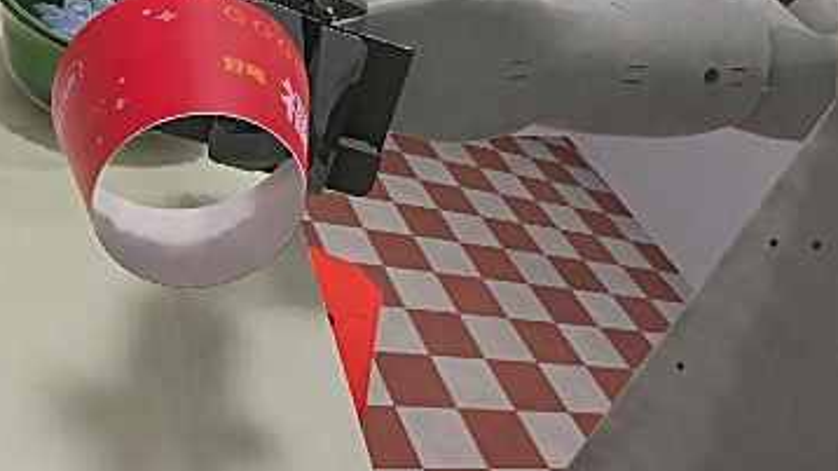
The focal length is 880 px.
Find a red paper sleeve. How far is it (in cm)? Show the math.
Location: (223, 73)
Edge pixels: (58, 137), (308, 137)
Span in pixels = 308 - 58 = 250 px
Physical span ≈ 7.3 cm
Distance from the camera = focal length × physical span / span in pixels = 880 × 7.3 / 250 = 25.7 cm
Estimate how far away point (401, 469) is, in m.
1.493
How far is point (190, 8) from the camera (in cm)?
25.6
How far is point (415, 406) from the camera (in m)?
1.646
